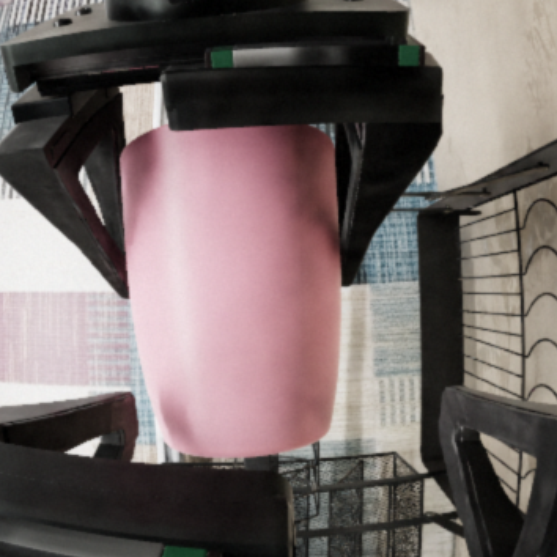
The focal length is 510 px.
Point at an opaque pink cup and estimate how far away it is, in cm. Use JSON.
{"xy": [246, 379], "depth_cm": 14.0}
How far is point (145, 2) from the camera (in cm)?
10.7
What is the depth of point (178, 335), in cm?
14.3
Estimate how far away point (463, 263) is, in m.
0.588
